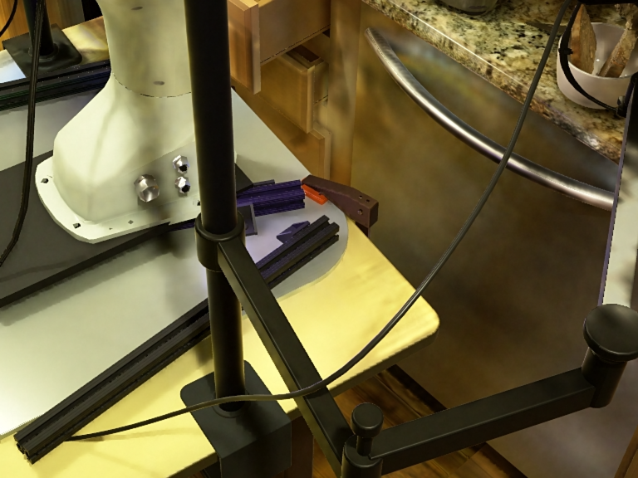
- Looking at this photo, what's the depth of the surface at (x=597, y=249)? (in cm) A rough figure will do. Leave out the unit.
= 141
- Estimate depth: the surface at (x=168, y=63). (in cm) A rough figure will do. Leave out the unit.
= 105
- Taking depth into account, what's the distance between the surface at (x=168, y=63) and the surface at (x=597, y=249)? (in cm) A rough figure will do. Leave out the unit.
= 65
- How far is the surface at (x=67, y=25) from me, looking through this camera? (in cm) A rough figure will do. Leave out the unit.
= 196
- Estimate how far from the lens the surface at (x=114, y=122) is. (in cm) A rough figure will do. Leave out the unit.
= 111
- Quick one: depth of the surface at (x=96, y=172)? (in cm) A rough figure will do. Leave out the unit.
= 110
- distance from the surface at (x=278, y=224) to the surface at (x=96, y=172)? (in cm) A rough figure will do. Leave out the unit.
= 21
